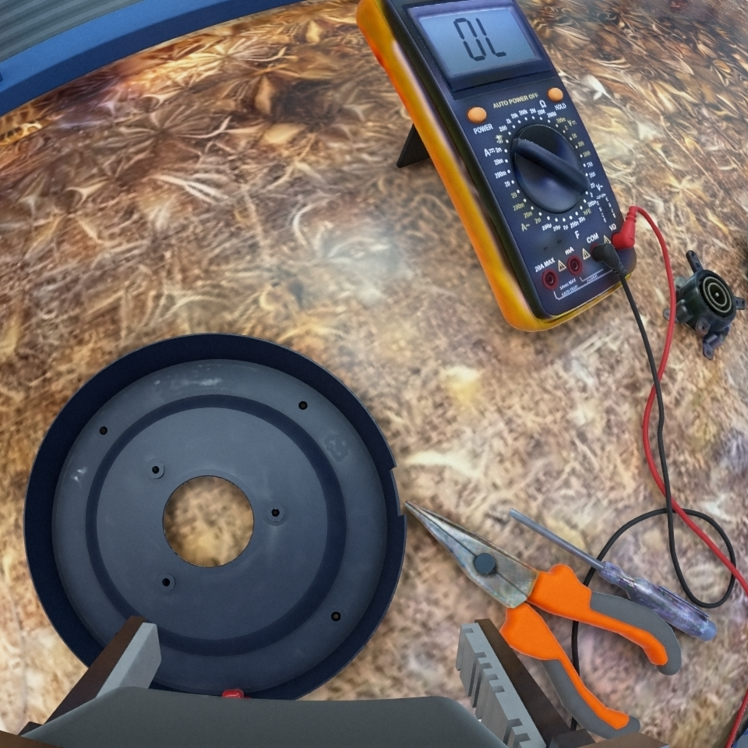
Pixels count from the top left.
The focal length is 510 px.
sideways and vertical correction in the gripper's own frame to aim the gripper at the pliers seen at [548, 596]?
right: 0.096 m, then down: 0.033 m
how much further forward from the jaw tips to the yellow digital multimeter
~0.102 m
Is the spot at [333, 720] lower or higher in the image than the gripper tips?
lower
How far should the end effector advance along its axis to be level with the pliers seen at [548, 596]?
~0.076 m
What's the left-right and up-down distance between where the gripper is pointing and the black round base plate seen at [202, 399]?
left: 0.049 m, then up: 0.044 m
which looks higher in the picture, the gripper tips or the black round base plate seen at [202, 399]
the black round base plate seen at [202, 399]
